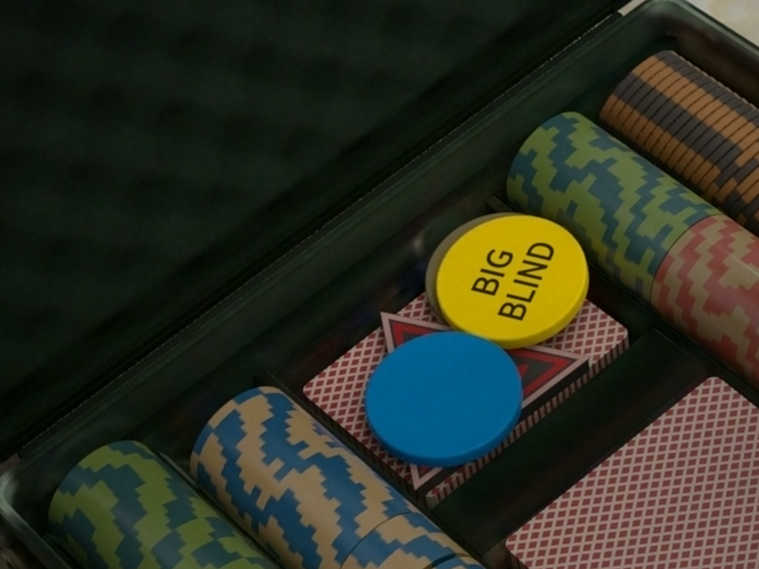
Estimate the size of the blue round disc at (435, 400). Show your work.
True size ≈ 4.9 cm
Opposite edges: (366, 418), (520, 380)
Apparent size = √((520 − 366)² + (418 − 380)²) = 159 px
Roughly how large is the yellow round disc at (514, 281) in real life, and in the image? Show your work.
True size ≈ 4.9 cm
Opposite edges: (440, 306), (585, 258)
Apparent size = √((585 − 440)² + (306 − 258)²) = 153 px
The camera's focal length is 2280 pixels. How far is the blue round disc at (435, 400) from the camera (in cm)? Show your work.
Depth = focal length × true size / apparent size = 2280 × 4.9 / 159 = 70.3 cm
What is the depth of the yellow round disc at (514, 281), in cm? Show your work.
Depth = focal length × true size / apparent size = 2280 × 4.9 / 153 = 73.0 cm
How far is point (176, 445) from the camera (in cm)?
72.3
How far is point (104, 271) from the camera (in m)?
0.716
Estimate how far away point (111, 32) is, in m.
0.699
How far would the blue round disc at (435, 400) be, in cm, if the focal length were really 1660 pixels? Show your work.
Depth = focal length × true size / apparent size = 1660 × 4.9 / 159 = 51.2 cm
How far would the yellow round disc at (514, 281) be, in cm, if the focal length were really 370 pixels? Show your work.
Depth = focal length × true size / apparent size = 370 × 4.9 / 153 = 11.8 cm
